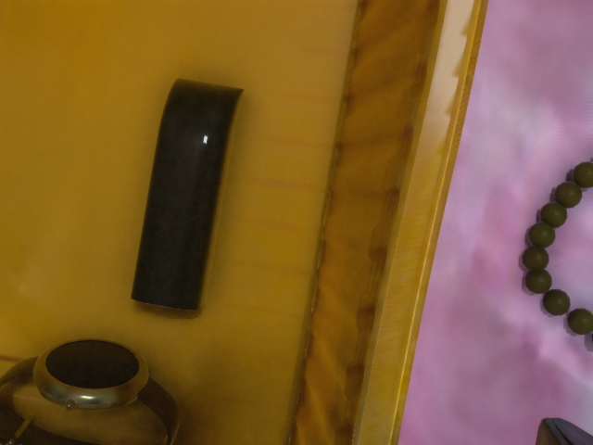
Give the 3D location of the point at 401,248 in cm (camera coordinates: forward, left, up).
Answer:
(16.1, -2.5, -0.6)

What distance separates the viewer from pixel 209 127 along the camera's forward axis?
0.205 meters

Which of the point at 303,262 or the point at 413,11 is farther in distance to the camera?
the point at 303,262

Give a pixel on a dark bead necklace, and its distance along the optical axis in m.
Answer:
(548,212), 0.221 m

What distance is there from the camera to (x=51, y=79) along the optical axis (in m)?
0.230

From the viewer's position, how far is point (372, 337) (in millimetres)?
162

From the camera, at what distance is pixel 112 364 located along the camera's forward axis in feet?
0.709

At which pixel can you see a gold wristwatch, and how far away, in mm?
(107, 375), 210 mm

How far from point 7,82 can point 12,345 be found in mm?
89

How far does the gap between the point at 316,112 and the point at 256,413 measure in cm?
10.2

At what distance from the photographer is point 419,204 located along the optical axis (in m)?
0.161

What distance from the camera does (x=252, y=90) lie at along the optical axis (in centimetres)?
22.7

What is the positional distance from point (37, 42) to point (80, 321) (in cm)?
9.5

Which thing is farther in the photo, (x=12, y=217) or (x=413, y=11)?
(x=12, y=217)

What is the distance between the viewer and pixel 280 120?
0.227 metres

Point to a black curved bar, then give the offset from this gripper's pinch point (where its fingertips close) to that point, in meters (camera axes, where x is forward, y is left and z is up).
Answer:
[203, 123], offset (0.104, 0.026, 0.066)

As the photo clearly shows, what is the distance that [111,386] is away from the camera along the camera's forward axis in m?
0.206

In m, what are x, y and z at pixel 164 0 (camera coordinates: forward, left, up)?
(0.227, 0.044, 0.073)

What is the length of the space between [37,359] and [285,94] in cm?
11.5
